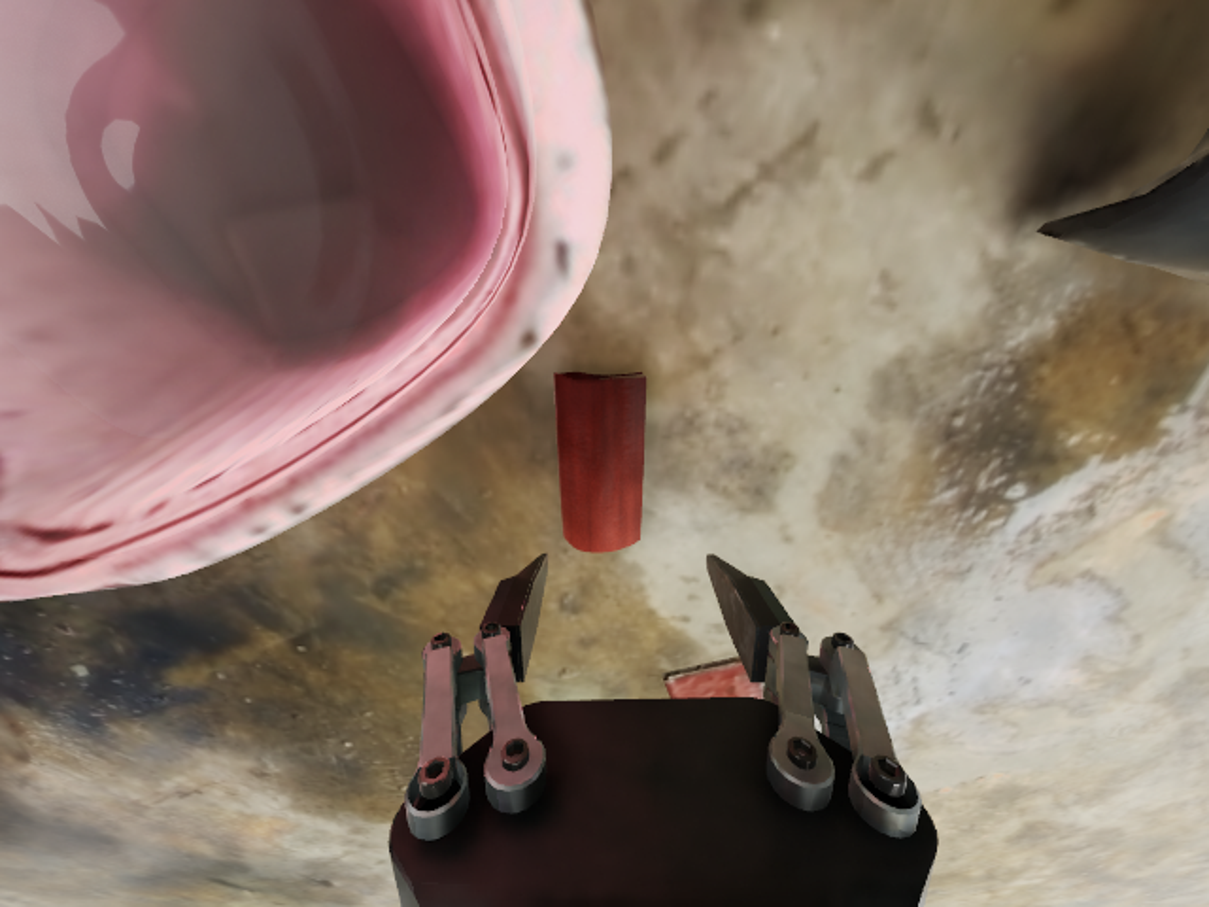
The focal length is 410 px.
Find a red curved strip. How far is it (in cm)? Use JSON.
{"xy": [584, 454], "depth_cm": 20.4}
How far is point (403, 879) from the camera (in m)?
0.064
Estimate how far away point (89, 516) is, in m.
0.110
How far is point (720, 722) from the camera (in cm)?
8.8
